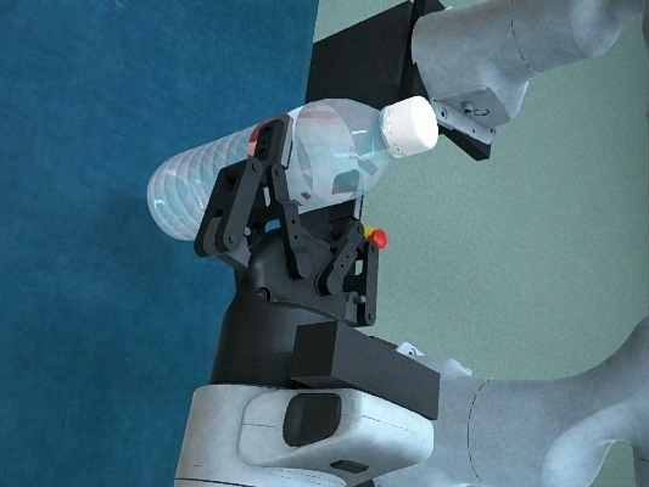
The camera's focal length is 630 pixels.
Prompt: The spot at [87, 251] vs the spot at [336, 373], which is nearer the lens?
1) the spot at [336, 373]
2) the spot at [87, 251]
Response: 1

Prompt: Order the spot at [66, 381] and the spot at [252, 197] by distance to the camera: which is closest?
1) the spot at [252, 197]
2) the spot at [66, 381]
Response: 1

Prompt: Quick one: depth of the spot at [94, 14]?
1) 0.184 m
2) 0.544 m
3) 0.316 m
Response: 2

Prompt: How far into the scene is the spot at [77, 102], counting from the camera?
1) 0.339 m
2) 0.525 m
Response: 2

Prompt: Measure how far the spot at [66, 381] and the spot at [585, 403] are from each other.
1) 0.136 m
2) 0.293 m
3) 0.430 m
4) 0.200 m
Response: 3

Prompt: How far back from the lens is the spot at [585, 403]?
1) 0.282 m
2) 0.539 m
Response: 2

